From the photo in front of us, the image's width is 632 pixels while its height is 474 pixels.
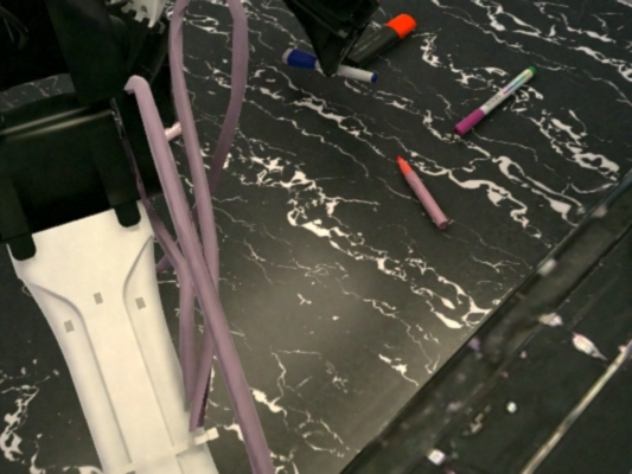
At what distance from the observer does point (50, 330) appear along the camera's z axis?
661 mm

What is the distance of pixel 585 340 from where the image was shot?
63.7 cm

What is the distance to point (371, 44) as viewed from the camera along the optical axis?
0.890 metres

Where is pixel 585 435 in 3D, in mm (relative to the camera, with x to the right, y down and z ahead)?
(207, 153, 579)

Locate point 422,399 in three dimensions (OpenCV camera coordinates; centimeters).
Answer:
(8.6, 13.2, 61.1)

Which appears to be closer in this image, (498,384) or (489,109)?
(498,384)

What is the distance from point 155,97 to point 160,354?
1.413 ft

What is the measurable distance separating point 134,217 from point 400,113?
521 millimetres

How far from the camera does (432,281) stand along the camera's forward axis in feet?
2.231

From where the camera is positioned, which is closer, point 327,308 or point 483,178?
point 327,308

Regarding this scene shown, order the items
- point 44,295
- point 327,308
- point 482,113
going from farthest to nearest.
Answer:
1. point 482,113
2. point 327,308
3. point 44,295

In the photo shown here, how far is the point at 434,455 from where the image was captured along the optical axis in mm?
576

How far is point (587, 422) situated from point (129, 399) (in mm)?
385

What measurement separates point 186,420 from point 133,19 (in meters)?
0.435

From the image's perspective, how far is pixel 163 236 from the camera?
392 millimetres

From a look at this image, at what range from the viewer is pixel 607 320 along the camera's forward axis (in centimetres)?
64.9

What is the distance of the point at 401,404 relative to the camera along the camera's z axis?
0.602m

